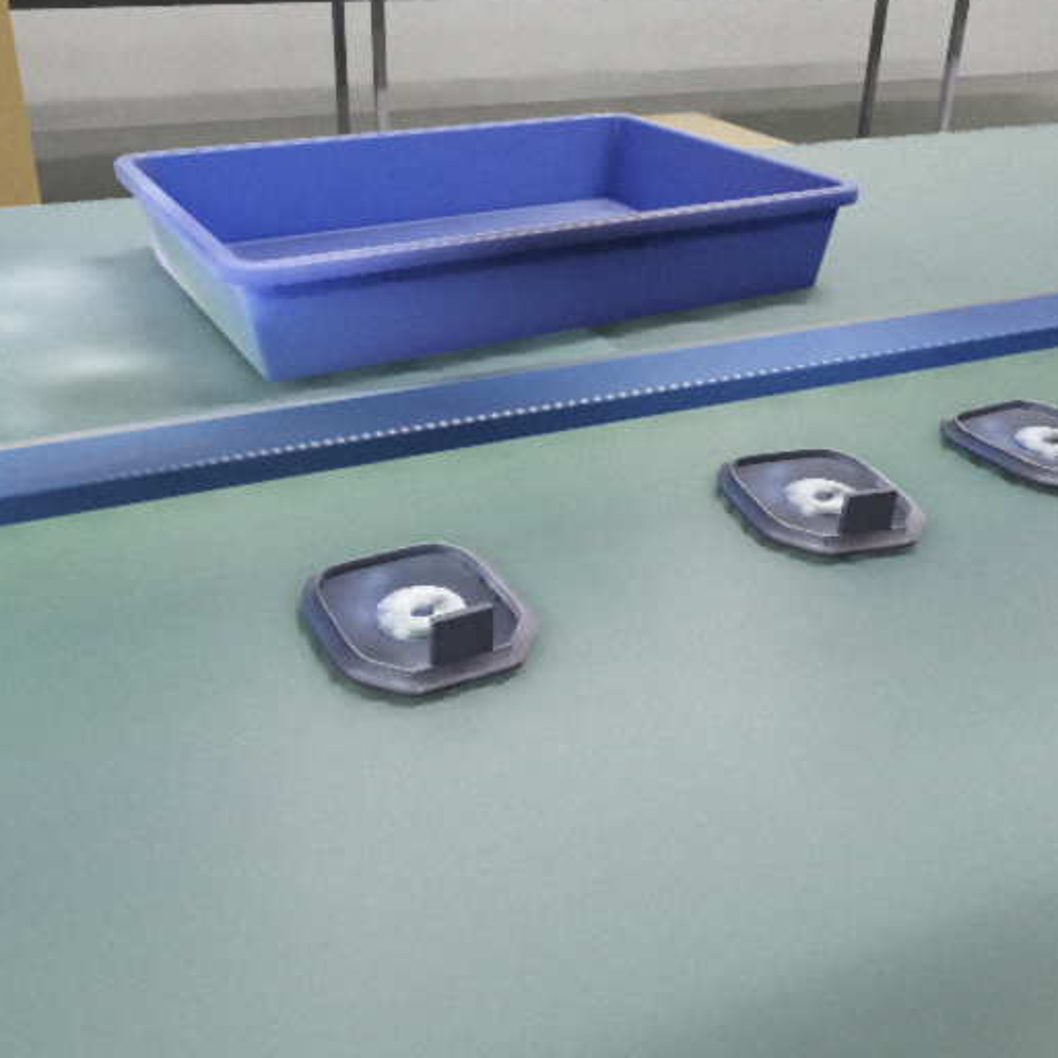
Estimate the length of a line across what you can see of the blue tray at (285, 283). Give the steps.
Real span ≈ 33.4 cm
Edge pixels: (167, 270), (837, 212)
Apparent span = √((837 - 167)² + (270 - 212)²) = 673 px
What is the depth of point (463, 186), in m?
0.729
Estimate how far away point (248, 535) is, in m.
0.403
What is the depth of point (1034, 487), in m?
0.442
